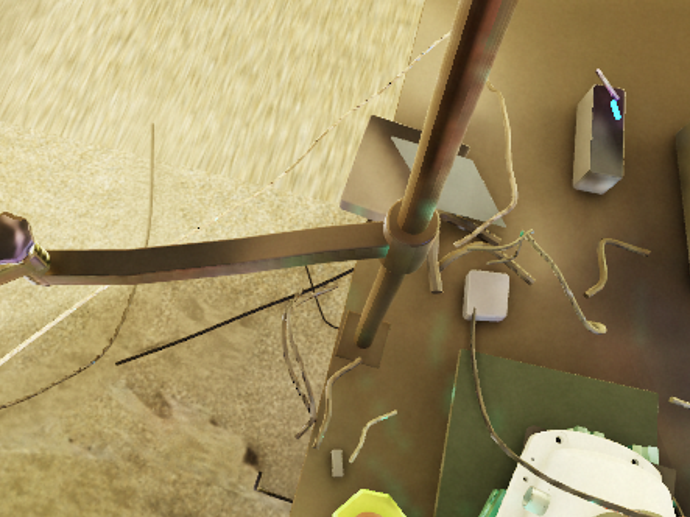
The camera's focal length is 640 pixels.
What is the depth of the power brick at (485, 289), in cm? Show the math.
Real size ≈ 6.0 cm
Edge pixels: (484, 320), (487, 271)
Size in pixels = √((487 - 484)² + (320 - 271)²) = 49 px
Distance = focal length · real size / size in pixels = 640 · 6.0 / 49 = 78.4 cm
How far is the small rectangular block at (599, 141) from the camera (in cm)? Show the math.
Real size ≈ 15.5 cm
Edge pixels: (596, 192), (603, 75)
Size in pixels = √((603 - 596)² + (192 - 75)²) = 117 px
Distance = focal length · real size / size in pixels = 640 · 15.5 / 117 = 84.8 cm
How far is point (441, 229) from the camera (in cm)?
81.5
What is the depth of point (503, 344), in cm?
76.4
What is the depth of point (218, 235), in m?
1.61
